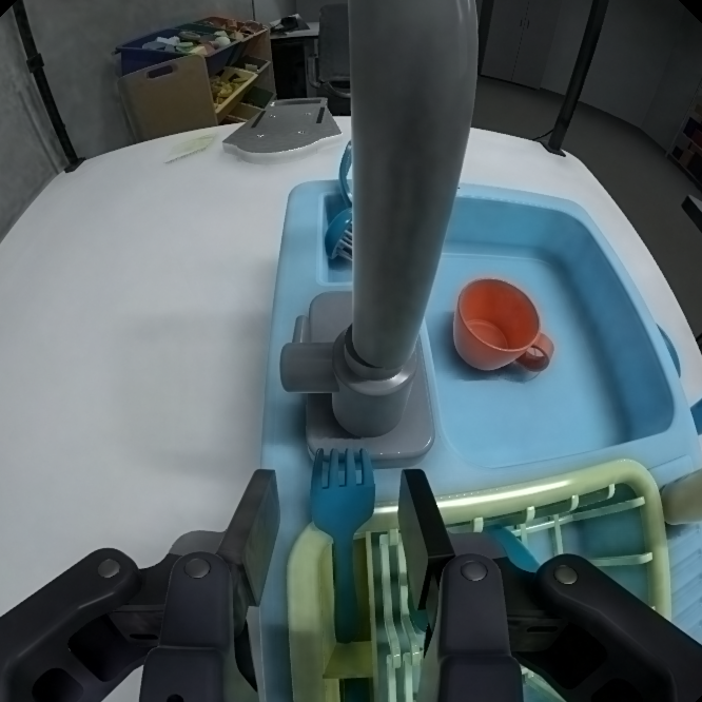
Tell me the distance from the viewpoint to the grey flat board at [297, 133]. Answer in inches.
About 17.8 inches
The grey toy faucet at [422, 125] is how far from the camera? Answer in inches.
About 1.3 inches
Is distance camera to the point at [415, 326] smaller than 1 inch? (Y/N)
N
